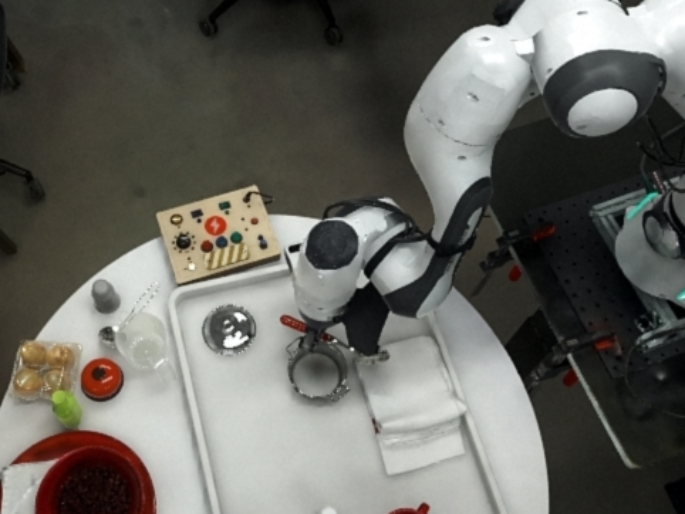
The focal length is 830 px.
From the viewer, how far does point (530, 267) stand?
1394 mm

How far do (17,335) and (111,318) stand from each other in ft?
2.81

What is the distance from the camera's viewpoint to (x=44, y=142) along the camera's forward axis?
2411 mm

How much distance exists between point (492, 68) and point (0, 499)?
979 millimetres

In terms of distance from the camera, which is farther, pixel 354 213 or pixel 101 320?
pixel 101 320

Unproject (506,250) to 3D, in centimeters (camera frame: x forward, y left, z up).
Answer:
(142.8, -27.7, 1.2)

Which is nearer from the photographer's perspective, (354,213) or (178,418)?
(354,213)

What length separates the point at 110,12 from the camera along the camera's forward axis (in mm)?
2639

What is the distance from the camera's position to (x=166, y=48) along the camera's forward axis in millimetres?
2597

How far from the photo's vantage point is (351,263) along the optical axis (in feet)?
3.55

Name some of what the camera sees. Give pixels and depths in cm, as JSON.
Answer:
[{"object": "wooden busy board", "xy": [222, 219], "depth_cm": 150.9}, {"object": "white folded cloth", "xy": [411, 389], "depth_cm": 141.2}]

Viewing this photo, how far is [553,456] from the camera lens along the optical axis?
2.17 m

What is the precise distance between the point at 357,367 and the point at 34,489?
547 millimetres

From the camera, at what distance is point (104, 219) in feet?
7.63

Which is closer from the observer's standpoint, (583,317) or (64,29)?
(583,317)

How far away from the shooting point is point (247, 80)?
2.57m

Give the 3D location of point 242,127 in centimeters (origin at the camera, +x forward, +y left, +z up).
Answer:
(249.8, 30.5, 39.6)

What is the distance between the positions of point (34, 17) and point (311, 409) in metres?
1.84
